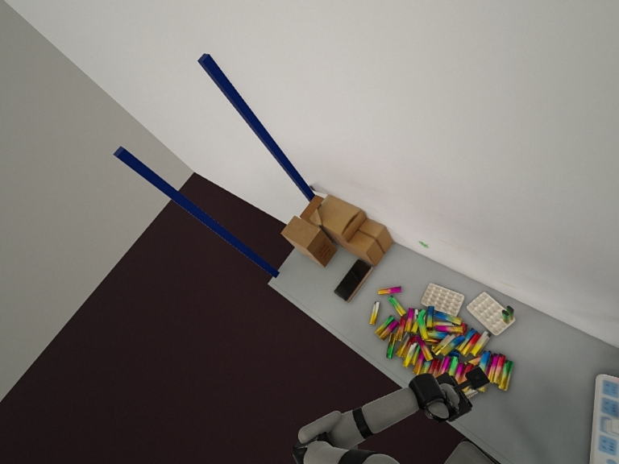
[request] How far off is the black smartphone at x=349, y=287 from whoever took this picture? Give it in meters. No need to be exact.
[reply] It's about 1.3 m away.
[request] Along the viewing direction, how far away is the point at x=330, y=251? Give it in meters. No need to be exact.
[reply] About 1.4 m from the camera.
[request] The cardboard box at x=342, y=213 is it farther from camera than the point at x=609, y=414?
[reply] Yes
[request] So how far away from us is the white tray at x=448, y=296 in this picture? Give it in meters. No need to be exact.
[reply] Looks like 1.2 m.
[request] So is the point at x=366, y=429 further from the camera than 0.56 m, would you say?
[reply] Yes
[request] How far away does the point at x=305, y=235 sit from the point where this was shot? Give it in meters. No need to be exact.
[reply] Close to 1.3 m.
